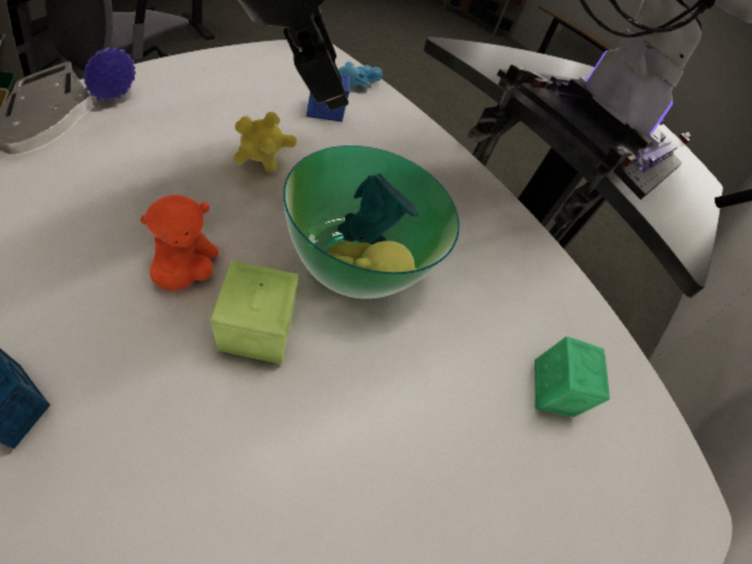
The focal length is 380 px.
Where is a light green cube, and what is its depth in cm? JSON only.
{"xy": [261, 301], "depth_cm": 26.5}
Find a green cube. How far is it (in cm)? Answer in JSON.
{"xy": [582, 385], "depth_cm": 27.2}
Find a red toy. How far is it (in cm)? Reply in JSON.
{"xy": [168, 224], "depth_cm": 27.2}
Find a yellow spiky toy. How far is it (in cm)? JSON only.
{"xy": [261, 135], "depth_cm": 38.3}
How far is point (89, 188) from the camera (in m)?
0.366
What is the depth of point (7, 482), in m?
0.188
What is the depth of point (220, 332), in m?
0.263
